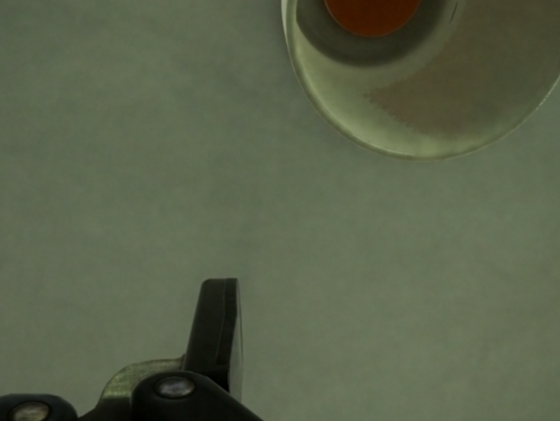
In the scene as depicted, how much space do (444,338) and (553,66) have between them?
176mm

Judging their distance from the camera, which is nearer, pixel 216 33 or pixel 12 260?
pixel 216 33

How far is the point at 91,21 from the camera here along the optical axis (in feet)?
1.09

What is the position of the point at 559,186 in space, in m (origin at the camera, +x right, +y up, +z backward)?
(0.119, 0.010, -0.373)

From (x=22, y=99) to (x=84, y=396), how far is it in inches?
5.35

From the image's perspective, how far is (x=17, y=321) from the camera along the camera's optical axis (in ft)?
1.22

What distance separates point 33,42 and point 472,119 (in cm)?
17.2

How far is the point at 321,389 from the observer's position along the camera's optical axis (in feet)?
1.30

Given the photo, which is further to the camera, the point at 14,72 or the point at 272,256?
the point at 272,256

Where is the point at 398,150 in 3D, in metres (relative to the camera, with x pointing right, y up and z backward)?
(0.034, 0.017, -0.250)

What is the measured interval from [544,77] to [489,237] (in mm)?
139

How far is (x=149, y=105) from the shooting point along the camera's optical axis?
34.5 cm

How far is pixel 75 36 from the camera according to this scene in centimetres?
33.3

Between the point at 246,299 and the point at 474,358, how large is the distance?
109mm

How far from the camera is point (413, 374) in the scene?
0.40m

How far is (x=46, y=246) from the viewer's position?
0.36 metres

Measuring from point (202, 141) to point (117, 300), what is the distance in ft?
0.26

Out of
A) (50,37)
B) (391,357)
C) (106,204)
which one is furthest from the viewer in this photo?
(391,357)

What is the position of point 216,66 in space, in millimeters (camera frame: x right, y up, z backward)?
(-25, 57, -342)

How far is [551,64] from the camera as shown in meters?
0.25

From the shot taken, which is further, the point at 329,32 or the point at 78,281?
the point at 78,281

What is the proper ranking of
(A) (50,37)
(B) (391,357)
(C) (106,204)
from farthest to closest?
1. (B) (391,357)
2. (C) (106,204)
3. (A) (50,37)

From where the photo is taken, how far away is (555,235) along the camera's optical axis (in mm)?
380
